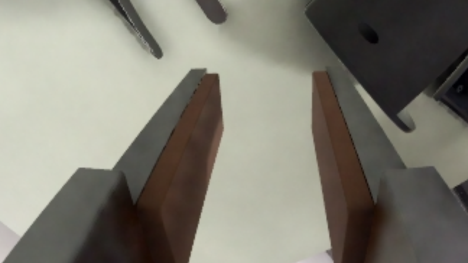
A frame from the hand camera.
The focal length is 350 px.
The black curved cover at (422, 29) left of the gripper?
No.

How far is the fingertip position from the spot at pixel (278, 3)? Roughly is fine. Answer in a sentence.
The gap from the gripper tips to the spot at pixel (278, 3) is around 9 centimetres.

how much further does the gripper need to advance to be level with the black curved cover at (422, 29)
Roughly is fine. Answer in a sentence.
The black curved cover at (422, 29) lies ahead of the gripper tips, along the gripper axis, by 4 centimetres.

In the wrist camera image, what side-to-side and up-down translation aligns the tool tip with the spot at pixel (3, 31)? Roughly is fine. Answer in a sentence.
Lining the jaws up with the spot at pixel (3, 31) requires a translation of 14 centimetres left and 1 centimetre up.

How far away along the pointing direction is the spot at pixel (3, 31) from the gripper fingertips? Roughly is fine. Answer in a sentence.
The along-axis distance from the fingertips to the spot at pixel (3, 31) works out to 6 centimetres.

